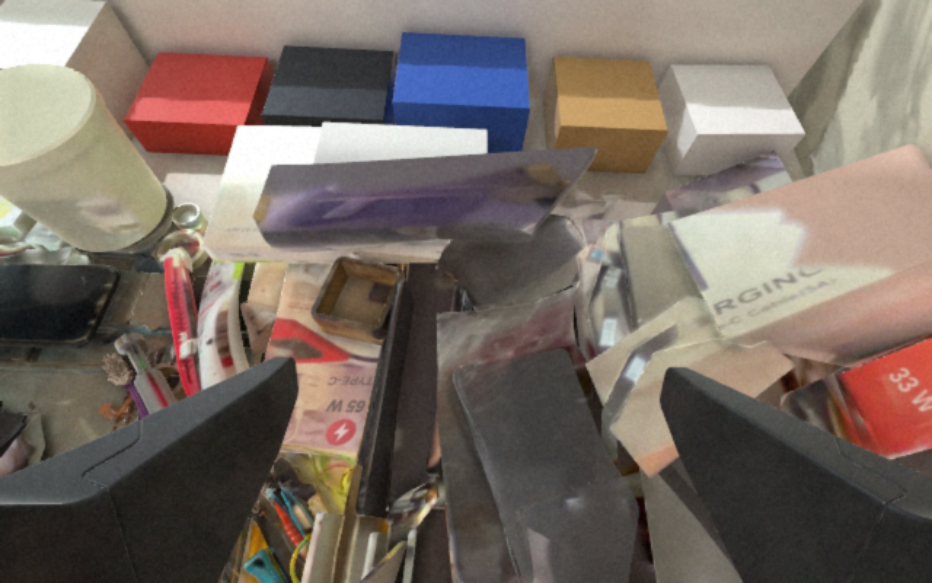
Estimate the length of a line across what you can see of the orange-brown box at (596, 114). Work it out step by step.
True span ≈ 12.5 cm
Edge pixels: (543, 112), (663, 118)
Span in pixels = √((663 − 543)² + (118 − 112)²) = 120 px
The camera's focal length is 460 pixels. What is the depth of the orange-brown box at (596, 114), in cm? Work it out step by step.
Distance from the camera = focal length × true span / span in pixels = 460 × 12.5 / 120 = 47.9 cm
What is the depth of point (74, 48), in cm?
40.9
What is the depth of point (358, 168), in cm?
32.7
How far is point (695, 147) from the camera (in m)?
0.458
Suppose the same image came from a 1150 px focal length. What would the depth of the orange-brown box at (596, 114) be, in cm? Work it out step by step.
Distance from the camera = focal length × true span / span in pixels = 1150 × 12.5 / 120 = 119.8 cm
